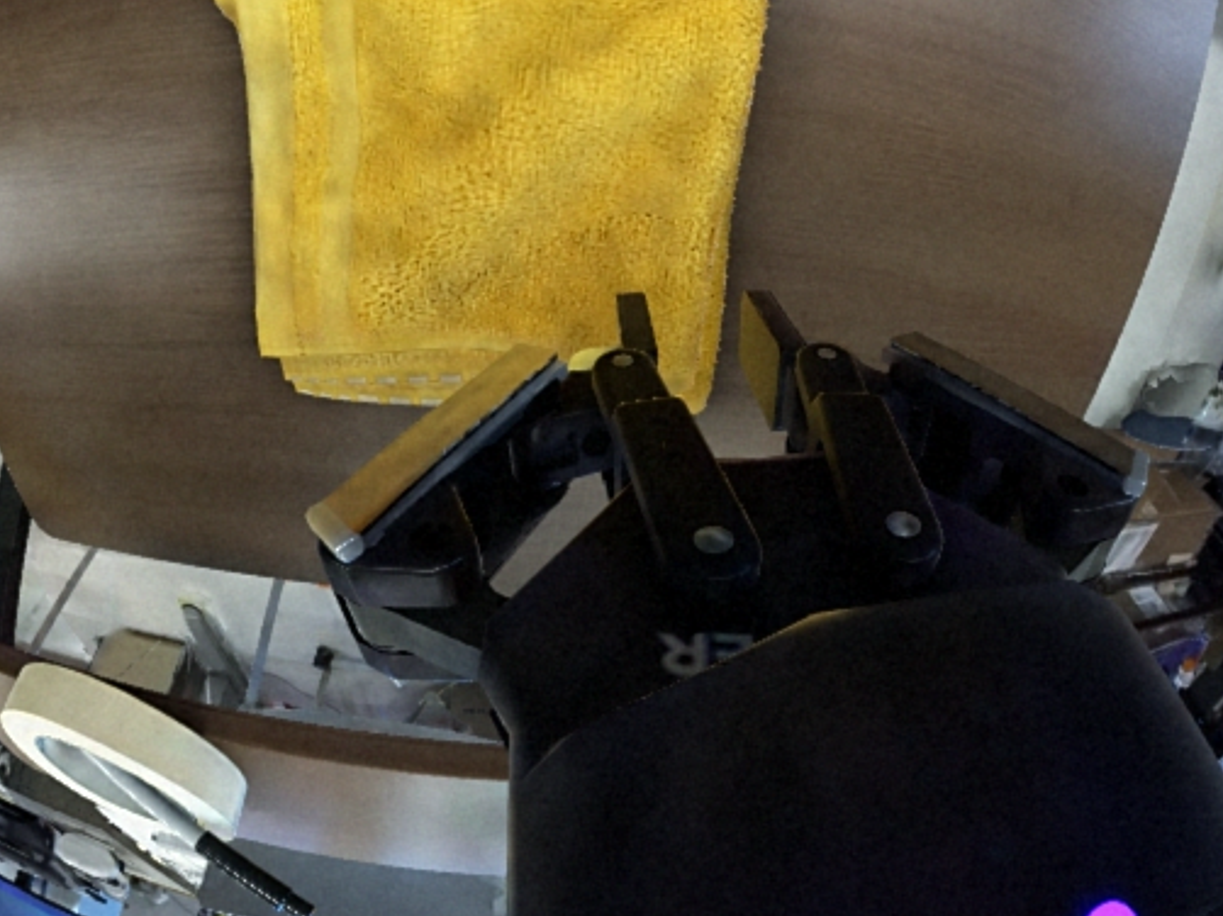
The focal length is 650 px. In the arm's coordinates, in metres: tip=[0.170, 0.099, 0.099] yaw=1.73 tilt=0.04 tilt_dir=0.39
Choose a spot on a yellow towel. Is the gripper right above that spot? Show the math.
Yellow towel: at (590, 115)
Where the gripper would land: (667, 254)
Offset right in the picture ≈ -0.024 m
Offset up in the picture ≈ 0.050 m
Picture right, in the arm's axes = (cos(yaw), sin(yaw)) = (cos(1.73), sin(1.73)) = (-0.159, 0.987)
Picture up, in the arm's axes = (-sin(yaw), cos(yaw)) = (-0.987, -0.159)
Move = offset right × picture right + offset up × picture up = -0.024 × (-0.159, 0.987) + 0.050 × (-0.987, -0.159) = (-0.046, -0.032) m
New position = tip + move = (0.170, 0.099) + (-0.046, -0.032) = (0.124, 0.067) m
Length of the move = √((-0.046)² + (-0.032)²) = 0.056 m
Lined up (within 0.02 m)? 0.056 ≥ 0.02, so no
